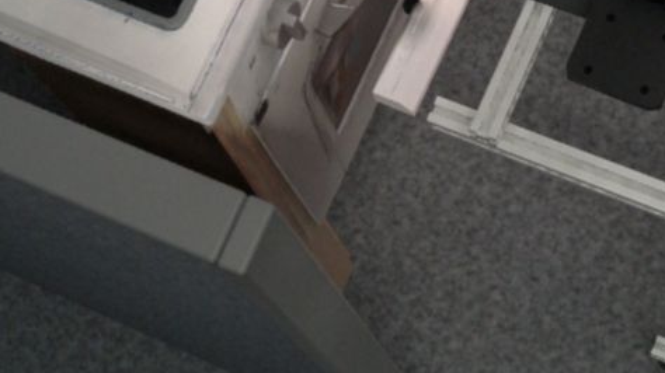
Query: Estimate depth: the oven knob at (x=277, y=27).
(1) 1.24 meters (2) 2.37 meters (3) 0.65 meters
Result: (1)
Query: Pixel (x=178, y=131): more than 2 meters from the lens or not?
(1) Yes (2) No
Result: (2)
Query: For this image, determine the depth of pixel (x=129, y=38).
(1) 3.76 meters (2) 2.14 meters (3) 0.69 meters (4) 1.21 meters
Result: (4)
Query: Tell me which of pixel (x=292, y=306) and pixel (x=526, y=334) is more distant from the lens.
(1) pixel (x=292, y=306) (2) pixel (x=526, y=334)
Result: (2)
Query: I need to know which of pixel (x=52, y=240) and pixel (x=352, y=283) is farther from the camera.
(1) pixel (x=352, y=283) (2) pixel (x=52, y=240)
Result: (1)
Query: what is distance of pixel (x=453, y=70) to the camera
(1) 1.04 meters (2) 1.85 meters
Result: (2)
